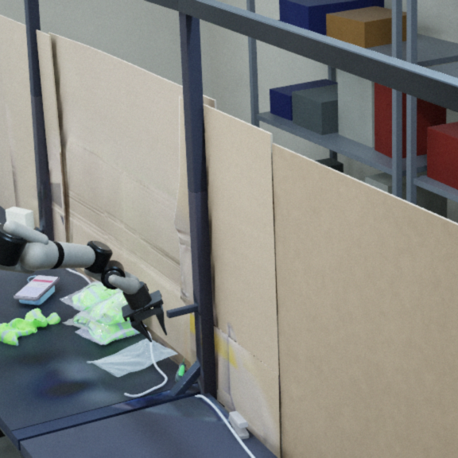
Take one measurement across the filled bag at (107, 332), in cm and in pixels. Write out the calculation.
Physical size ≈ 15.7 cm
Endpoints: (76, 331), (135, 334)
Size in the image = sqrt((135 - 76)^2 + (334 - 331)^2) = 59 px
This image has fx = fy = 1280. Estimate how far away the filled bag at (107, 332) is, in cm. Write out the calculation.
Distance = focal length * physical size / size in the image = 1280 * 15.7 / 59 = 340.6 cm
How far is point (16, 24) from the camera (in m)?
3.95
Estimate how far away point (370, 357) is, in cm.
240.7
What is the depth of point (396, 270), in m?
2.27
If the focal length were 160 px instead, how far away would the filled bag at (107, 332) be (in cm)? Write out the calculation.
Distance = focal length * physical size / size in the image = 160 * 15.7 / 59 = 42.6 cm
